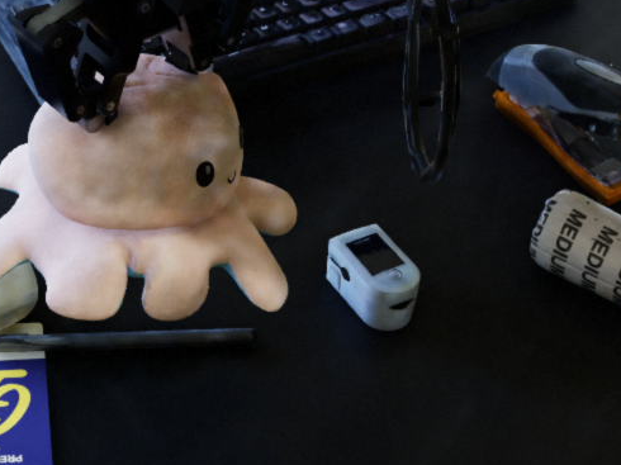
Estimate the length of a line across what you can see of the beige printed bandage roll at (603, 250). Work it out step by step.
Actual size ~ 5.0 cm
Edges: (585, 288), (620, 215)
Size in pixels = sqrt((620 - 585)**2 + (288 - 215)**2) = 81 px
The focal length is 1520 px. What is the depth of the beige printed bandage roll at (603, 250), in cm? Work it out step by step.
Depth = focal length * actual size / size in pixels = 1520 * 5.0 / 81 = 93.8 cm
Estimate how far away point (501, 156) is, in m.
1.054
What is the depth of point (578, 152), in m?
1.041
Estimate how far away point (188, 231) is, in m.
0.786
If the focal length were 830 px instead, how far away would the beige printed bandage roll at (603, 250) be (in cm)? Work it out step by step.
Depth = focal length * actual size / size in pixels = 830 * 5.0 / 81 = 51.2 cm
